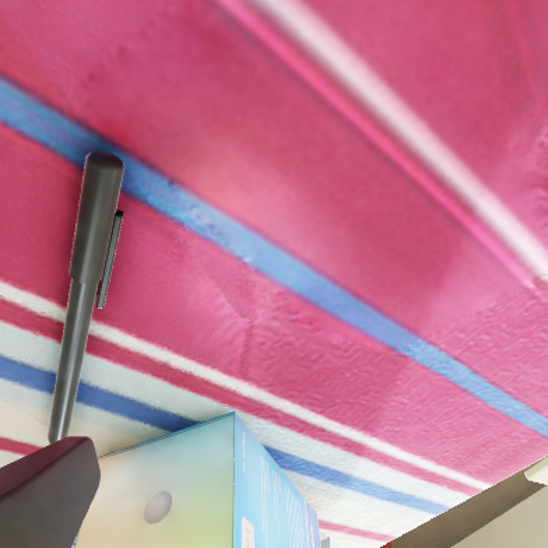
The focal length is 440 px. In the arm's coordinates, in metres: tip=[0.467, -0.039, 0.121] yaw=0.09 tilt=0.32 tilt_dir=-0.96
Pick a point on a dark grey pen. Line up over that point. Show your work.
Dark grey pen: pixel (88, 270)
Spot straight below the gripper: (293, 222)
Error right in the image ≈ -0.060 m
Error up in the image ≈ -0.005 m
Image right, in the arm's axes = (cos(yaw), sin(yaw)) = (cos(0.09), sin(0.09)) = (0.996, 0.090)
Image up, in the arm's axes = (-sin(yaw), cos(yaw)) = (-0.090, 0.996)
Move = error right × image right + error up × image up = -0.060 × (0.996, 0.090) + (-0.005) × (-0.090, 0.996) = (-0.059, -0.010) m
Goal = tip + move = (0.467, -0.039) + (-0.059, -0.010) = (0.408, -0.049) m
Length of the move = √((-0.059)² + (-0.010)²) = 0.060 m
Lined up before the move (within 0.02 m)? 0.060 ≥ 0.02, so no
